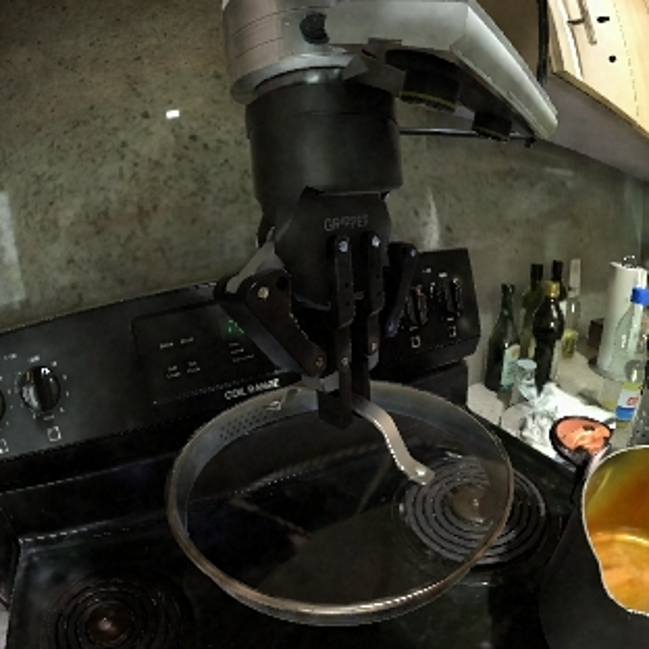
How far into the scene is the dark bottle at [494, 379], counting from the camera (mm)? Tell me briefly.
It's 762 millimeters away.
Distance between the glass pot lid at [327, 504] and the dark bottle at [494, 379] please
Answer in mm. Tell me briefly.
It's about 702 millimeters.
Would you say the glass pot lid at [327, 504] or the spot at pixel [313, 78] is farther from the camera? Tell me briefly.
I'd go with the glass pot lid at [327, 504].
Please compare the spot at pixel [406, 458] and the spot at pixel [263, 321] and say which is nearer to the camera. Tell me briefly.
the spot at pixel [263, 321]
